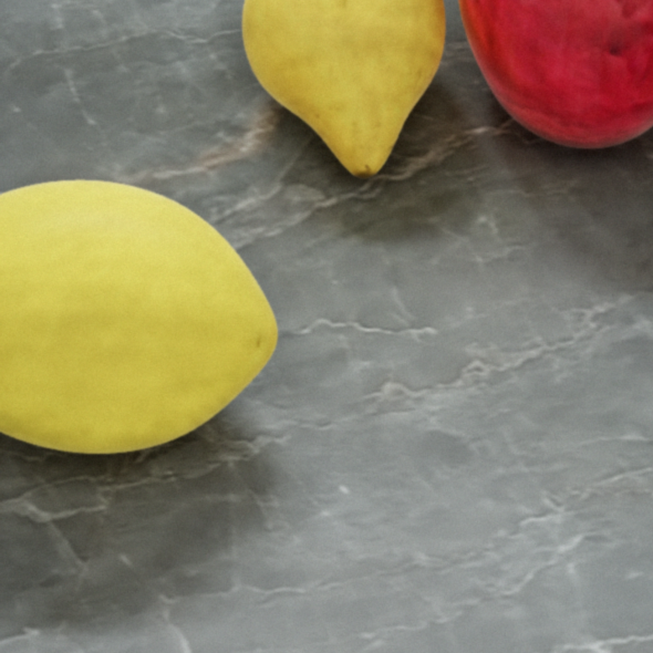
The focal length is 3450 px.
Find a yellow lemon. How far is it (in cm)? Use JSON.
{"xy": [137, 351], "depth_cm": 82.4}
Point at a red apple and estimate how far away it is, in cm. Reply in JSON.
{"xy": [612, 13], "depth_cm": 90.3}
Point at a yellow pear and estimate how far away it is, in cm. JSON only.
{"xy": [339, 31], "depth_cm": 90.8}
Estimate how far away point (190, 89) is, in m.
0.95
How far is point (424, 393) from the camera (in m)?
0.89
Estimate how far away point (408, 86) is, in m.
0.92
